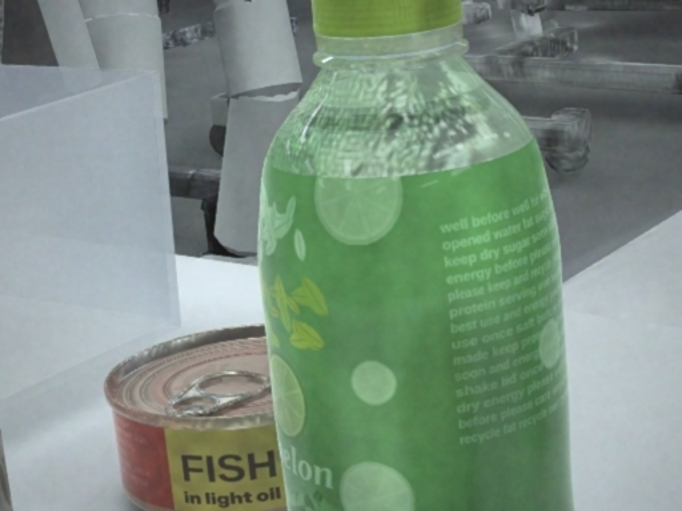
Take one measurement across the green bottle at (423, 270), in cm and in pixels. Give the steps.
Real size ≈ 6.1 cm
Edges: (259, 281), (560, 262)
Size in the image = √((560 - 259)² + (281 - 262)²) = 302 px
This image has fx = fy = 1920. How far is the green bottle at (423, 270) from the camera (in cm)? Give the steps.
Distance = focal length · real size / size in the image = 1920 · 6.1 / 302 = 38.8 cm
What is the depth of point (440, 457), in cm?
38.0
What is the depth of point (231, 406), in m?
0.51
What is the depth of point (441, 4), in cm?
37.6
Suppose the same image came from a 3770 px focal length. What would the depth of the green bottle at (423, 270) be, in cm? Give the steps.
Distance = focal length · real size / size in the image = 3770 · 6.1 / 302 = 76.1 cm
